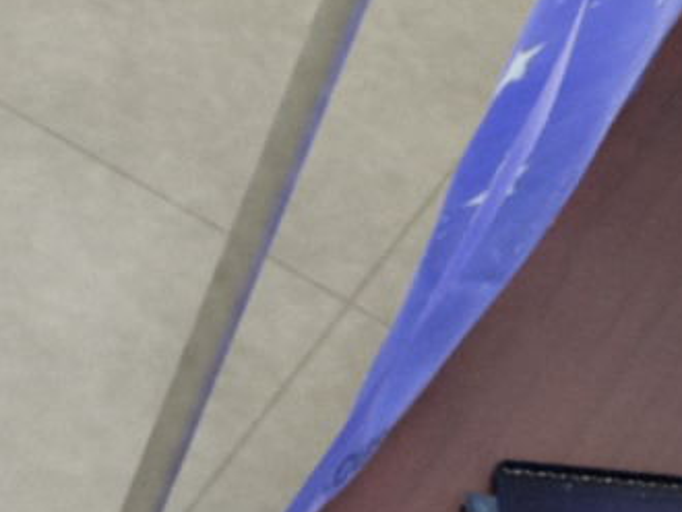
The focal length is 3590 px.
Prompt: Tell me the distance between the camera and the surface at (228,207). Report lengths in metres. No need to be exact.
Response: 3.6 m

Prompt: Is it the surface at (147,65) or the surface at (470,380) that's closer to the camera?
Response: The surface at (470,380)

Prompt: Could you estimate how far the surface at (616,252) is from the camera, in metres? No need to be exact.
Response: 2.6 m

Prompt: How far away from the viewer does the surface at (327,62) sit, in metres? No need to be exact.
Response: 1.8 m

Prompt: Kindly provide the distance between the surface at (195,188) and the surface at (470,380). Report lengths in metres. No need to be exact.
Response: 1.2 m

